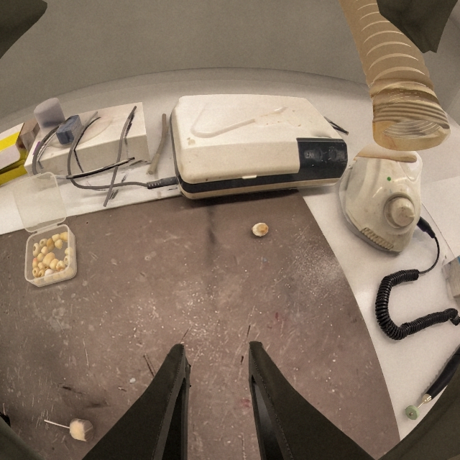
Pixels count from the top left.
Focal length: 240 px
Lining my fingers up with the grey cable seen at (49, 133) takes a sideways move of 20.9 cm left.
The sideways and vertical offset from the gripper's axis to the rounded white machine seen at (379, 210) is 18.6 cm right and 1.2 cm up.
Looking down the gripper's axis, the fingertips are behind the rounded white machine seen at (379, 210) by 14.4 cm.
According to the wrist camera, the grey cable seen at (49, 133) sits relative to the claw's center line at 10.7 cm up.
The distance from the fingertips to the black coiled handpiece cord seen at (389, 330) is 20.5 cm.
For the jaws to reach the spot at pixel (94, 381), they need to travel 10.9 cm left, 9.4 cm down and 2.8 cm forward.
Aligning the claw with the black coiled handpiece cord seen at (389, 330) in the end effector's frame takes 17.6 cm right and 8.9 cm down.
